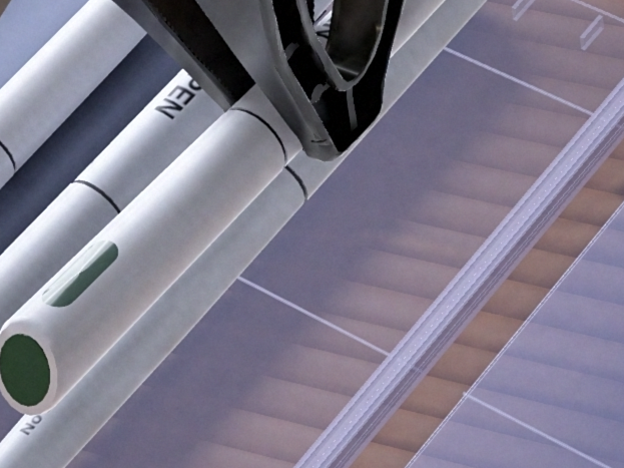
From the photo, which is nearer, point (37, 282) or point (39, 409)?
point (39, 409)

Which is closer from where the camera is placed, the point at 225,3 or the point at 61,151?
the point at 225,3

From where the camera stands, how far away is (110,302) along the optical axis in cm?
38.6

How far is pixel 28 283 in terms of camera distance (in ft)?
1.483

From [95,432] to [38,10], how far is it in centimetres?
10.0

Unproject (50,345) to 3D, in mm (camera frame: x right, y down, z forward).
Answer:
(-36, 15, 381)

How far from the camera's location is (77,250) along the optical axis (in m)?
0.457

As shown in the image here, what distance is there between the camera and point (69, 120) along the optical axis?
1.605 ft

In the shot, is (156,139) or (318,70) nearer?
(318,70)

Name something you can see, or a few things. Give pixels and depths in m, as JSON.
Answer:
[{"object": "marker", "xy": [63, 65], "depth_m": 0.482}]

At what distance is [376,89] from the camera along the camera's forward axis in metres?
0.417

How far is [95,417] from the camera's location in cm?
43.7

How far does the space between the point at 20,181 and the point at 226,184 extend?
9.0 cm

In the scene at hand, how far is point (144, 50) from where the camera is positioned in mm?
497

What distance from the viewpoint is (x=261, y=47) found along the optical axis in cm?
37.8

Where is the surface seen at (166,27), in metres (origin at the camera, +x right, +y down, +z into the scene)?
(-0.021, -0.029, 0.395)

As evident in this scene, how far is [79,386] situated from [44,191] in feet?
0.175

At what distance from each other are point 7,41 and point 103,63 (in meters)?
0.026
